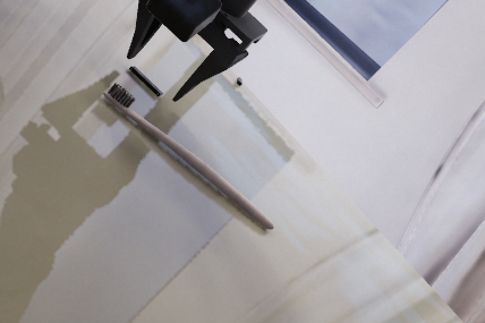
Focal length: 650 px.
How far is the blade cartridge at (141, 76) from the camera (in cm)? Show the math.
Actual size ≈ 3.9 cm
Endpoints: (131, 66), (160, 95)
Apparent size = sqrt((160 - 131)^2 + (95 - 66)^2) = 41 px
Distance = focal length * actual size / apparent size = 650 * 3.9 / 41 = 61.8 cm
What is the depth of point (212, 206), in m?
0.48
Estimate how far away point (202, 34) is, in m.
0.55
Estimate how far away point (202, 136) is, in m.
0.62
